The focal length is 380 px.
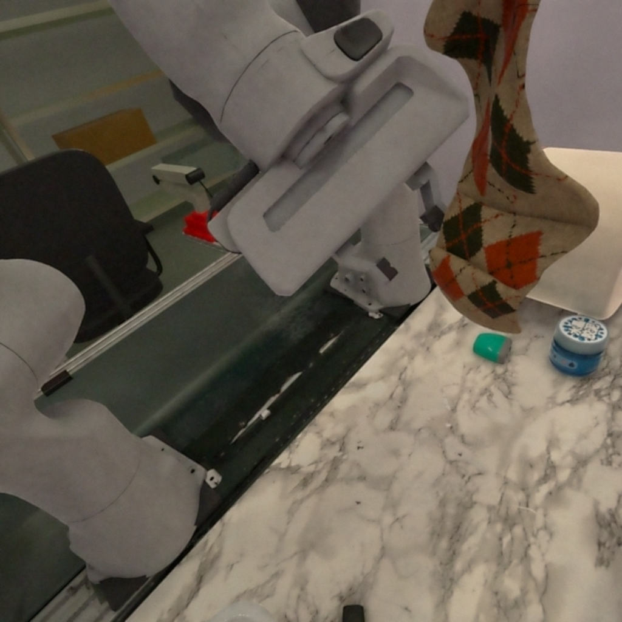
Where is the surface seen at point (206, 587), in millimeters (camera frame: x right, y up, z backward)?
(-128, -340, -464)

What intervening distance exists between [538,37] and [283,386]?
29.60 inches

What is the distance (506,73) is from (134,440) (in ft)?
1.64

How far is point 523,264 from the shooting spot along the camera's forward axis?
0.741ft

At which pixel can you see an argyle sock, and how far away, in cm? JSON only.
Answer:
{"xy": [509, 169], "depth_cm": 19.9}

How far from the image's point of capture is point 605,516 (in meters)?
0.43

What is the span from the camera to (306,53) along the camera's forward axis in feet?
0.79

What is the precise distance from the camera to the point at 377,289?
0.75 meters

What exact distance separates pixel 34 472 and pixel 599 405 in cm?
67.5

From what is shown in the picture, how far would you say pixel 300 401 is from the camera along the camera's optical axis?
2.139 ft

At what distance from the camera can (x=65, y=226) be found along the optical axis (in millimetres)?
1352

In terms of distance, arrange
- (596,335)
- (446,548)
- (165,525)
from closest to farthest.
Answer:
(446,548)
(165,525)
(596,335)

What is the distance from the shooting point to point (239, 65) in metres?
0.24

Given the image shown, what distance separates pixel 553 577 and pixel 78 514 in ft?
1.66

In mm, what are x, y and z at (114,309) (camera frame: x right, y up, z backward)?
(-857, 7, -1648)

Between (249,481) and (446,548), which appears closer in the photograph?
(446,548)

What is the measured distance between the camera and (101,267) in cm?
151.0

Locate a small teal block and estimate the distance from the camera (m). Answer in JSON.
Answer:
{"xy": [488, 343], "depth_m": 0.622}
